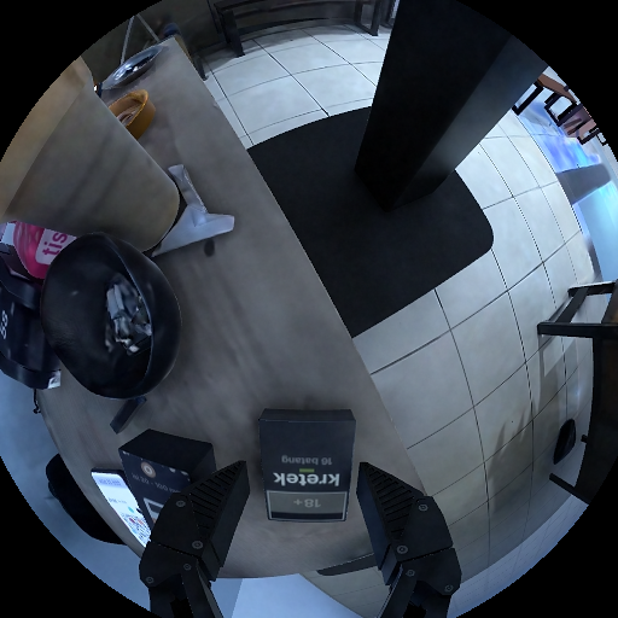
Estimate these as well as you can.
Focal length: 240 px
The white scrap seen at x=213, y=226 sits 17.0 centimeters from the gripper's fingertips.
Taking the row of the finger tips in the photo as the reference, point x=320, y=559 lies below it.
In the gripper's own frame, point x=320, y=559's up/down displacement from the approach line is 12.9 centimeters down.
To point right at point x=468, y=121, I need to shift 23.1 centimeters right and 37.5 centimeters up.
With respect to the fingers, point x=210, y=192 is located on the left.
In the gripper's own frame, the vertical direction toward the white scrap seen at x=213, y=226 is up.
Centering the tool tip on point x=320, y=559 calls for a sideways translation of 1.5 centimeters right.
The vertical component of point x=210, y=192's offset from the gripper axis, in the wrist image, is 19.0 centimeters up.
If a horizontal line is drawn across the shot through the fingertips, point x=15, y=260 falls above it.
